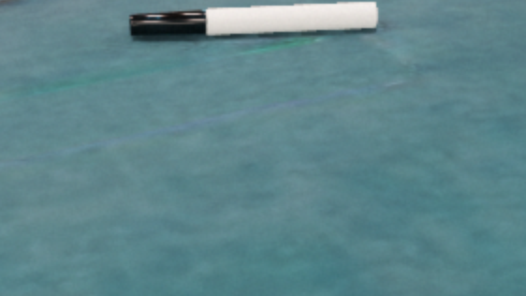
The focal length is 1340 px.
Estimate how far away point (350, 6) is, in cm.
80.1
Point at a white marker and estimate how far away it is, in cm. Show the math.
Location: (274, 14)
Edges: (205, 22), (377, 14)
Span in the image = sqrt((377 - 205)^2 + (22 - 14)^2) = 172 px
Physical span ≈ 10.3 cm
Depth = focal length * physical span / span in the image = 1340 * 10.3 / 172 = 80.2 cm
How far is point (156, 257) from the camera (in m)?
0.555
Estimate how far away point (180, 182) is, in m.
0.620
